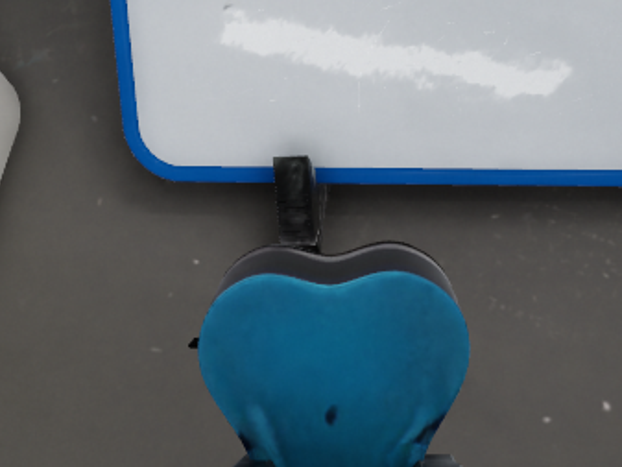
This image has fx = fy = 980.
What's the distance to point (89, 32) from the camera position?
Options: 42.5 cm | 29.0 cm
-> 42.5 cm
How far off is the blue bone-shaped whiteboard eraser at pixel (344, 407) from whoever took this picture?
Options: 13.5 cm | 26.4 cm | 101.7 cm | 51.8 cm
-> 13.5 cm
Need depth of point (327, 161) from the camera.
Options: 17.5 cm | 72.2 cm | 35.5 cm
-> 35.5 cm
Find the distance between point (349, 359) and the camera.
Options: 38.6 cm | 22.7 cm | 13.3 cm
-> 13.3 cm
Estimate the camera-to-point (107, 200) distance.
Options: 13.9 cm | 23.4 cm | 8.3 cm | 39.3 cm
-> 39.3 cm
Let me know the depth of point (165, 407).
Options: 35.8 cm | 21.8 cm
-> 35.8 cm
